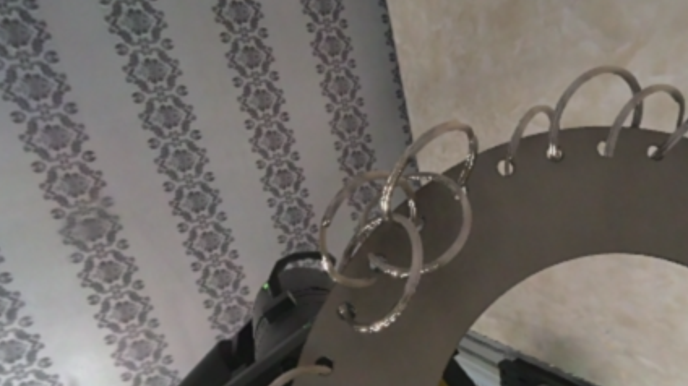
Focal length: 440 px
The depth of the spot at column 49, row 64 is 57 cm.
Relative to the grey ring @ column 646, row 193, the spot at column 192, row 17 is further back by 55 cm.
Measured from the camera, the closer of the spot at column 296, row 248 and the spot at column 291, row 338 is the spot at column 291, row 338.
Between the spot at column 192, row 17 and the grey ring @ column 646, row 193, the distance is 65 cm.
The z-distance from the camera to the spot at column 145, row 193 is 61 cm.
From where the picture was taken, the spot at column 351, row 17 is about 74 cm away.
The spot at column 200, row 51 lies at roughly 64 cm from the camera.
